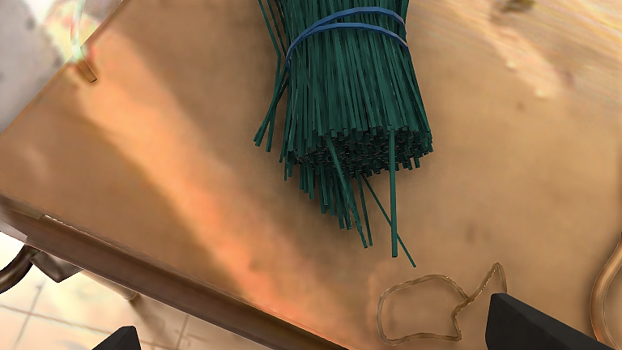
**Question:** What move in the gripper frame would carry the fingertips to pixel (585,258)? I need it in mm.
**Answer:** right 98 millimetres, then down 19 millimetres, then forward 50 millimetres

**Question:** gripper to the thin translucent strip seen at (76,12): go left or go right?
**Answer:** left

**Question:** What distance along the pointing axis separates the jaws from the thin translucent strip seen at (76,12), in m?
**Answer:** approx. 0.105 metres

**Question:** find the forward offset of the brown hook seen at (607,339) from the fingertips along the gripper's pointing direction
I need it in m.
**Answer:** approx. 0.028 metres

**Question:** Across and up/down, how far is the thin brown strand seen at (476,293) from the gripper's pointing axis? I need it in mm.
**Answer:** right 55 millimetres, then down 23 millimetres

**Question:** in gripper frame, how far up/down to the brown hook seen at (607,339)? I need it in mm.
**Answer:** down 35 millimetres

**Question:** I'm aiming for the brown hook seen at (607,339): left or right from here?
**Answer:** right

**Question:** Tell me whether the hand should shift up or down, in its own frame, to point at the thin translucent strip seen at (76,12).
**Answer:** up

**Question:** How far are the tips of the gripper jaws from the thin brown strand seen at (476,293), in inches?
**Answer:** approx. 2.8 inches

